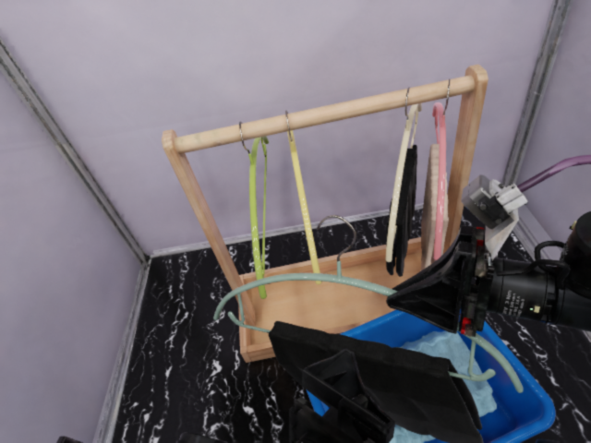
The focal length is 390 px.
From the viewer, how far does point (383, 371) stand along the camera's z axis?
20.00 inches

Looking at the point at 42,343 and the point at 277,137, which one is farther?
the point at 277,137

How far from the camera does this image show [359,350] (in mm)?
511

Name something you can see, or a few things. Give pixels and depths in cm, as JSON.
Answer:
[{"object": "lime green hanger", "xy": [259, 264], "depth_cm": 62.7}, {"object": "yellow hanger", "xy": [300, 195], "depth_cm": 66.0}, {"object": "pale green hanger", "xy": [363, 285], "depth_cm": 46.9}, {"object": "pink hanger", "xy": [438, 242], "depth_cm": 63.4}, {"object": "cream hanger", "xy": [406, 134], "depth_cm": 69.7}]

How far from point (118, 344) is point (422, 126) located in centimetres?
106.1

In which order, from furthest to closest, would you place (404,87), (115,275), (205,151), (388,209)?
(388,209)
(115,275)
(205,151)
(404,87)

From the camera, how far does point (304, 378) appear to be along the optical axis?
1.300 ft

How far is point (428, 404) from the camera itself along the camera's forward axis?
0.516 meters

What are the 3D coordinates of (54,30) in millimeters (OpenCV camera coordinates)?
(-510, -405, 823)

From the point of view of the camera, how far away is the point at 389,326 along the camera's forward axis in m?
0.861

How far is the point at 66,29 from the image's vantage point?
825 mm

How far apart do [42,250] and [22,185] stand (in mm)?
147

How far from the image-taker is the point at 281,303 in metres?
1.066

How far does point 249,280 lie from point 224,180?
303 millimetres

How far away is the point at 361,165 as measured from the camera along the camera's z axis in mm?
1163

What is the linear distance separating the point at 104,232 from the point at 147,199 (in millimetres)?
151

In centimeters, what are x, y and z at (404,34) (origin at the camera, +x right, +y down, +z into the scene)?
(25.3, -43.7, 90.6)

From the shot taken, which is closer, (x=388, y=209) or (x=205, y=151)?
(x=205, y=151)
